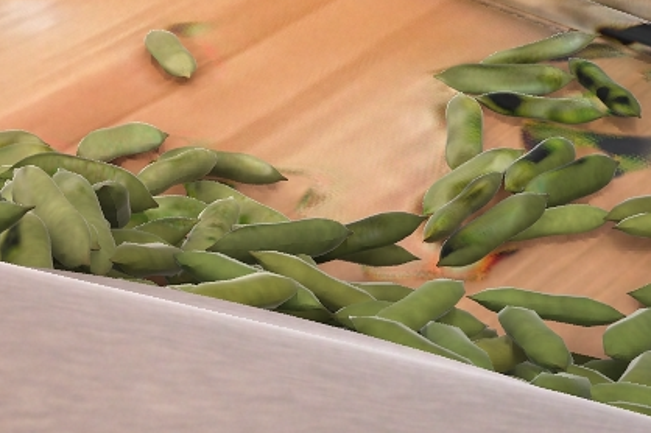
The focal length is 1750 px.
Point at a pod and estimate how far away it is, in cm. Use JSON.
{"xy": [128, 140], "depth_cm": 59.5}
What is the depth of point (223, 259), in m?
0.48
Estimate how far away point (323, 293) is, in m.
0.48
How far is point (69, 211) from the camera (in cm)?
44.6
